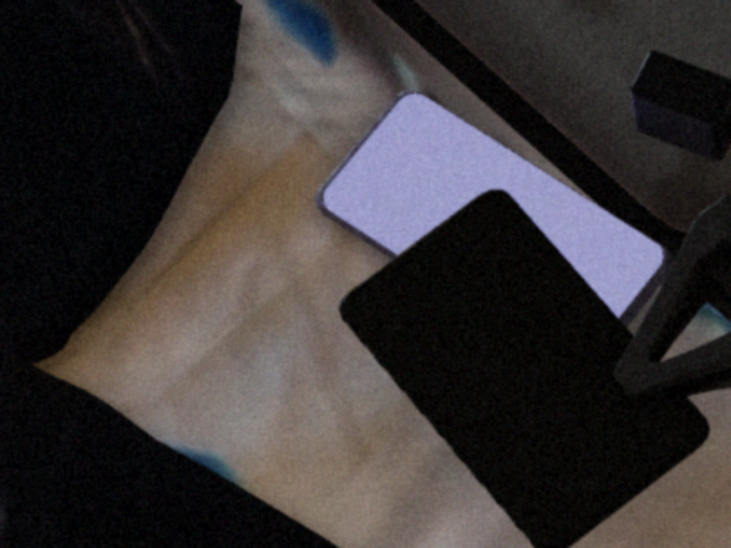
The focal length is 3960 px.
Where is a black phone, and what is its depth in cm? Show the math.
Position in the image: (480, 304)
Endpoints: (441, 439), (604, 302)
Apparent size = √((604 − 441)² + (439 − 302)²) = 213 px
Actual size ≈ 8.9 cm
Distance from the camera = focal length × actual size ÷ apparent size = 3960 × 8.9 ÷ 213 = 165.5 cm
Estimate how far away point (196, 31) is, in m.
1.788
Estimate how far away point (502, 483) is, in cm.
162.2
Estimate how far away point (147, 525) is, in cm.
168.9
